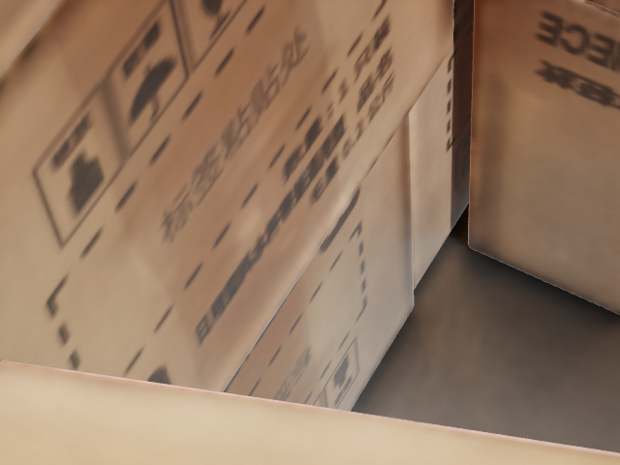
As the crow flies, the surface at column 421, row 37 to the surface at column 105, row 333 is 3.8 inches.
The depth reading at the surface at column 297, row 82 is 10.5 inches.
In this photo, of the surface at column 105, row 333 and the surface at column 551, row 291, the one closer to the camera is the surface at column 105, row 333.
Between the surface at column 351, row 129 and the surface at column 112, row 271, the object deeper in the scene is the surface at column 351, row 129.
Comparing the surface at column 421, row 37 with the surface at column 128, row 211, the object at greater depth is the surface at column 421, row 37.
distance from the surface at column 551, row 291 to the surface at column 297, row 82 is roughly 7.4 inches
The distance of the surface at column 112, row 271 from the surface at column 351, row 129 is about 2.9 inches.
